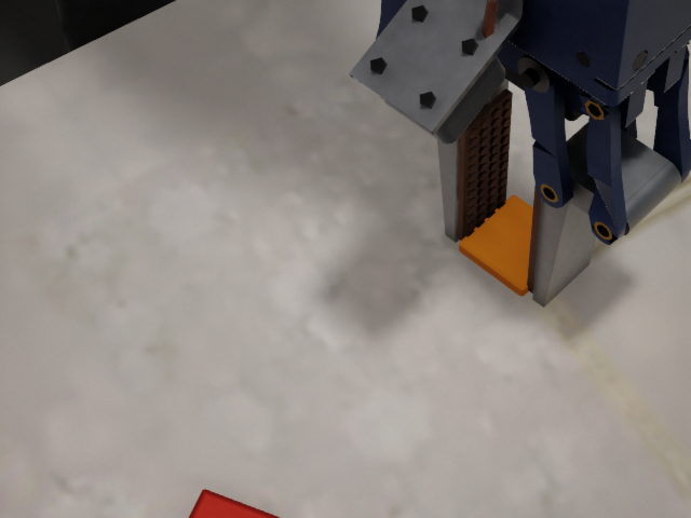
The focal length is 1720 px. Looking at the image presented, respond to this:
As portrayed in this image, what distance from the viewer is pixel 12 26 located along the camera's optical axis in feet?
3.575

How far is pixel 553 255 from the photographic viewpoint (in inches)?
19.15

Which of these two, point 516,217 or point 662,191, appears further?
point 516,217

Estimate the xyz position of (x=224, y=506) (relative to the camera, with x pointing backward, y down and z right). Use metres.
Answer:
(-0.472, 0.068, -0.033)

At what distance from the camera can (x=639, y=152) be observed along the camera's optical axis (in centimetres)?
45.8

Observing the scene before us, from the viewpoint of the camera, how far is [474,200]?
1.672 ft

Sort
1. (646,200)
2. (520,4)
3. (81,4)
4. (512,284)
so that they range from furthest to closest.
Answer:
1. (81,4)
2. (512,284)
3. (646,200)
4. (520,4)

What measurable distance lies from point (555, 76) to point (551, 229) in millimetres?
66

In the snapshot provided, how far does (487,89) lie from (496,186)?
105 millimetres

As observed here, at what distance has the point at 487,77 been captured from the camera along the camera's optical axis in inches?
16.23

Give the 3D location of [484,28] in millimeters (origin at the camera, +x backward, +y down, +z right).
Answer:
(-405, -54, 33)

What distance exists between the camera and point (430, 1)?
41.3 centimetres

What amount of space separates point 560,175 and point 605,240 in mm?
21

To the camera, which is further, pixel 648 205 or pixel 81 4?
pixel 81 4

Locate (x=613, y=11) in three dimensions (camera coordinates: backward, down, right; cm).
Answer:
(-38.1, -5.5, 5.9)

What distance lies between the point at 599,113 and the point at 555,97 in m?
0.014

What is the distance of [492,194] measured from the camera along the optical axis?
0.517 m

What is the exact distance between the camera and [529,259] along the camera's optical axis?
19.67 inches

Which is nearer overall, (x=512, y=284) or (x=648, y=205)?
(x=648, y=205)

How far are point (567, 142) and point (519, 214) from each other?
67mm

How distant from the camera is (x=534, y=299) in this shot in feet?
1.675

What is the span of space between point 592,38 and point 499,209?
13.9cm

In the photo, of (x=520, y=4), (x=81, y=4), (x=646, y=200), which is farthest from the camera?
(x=81, y=4)
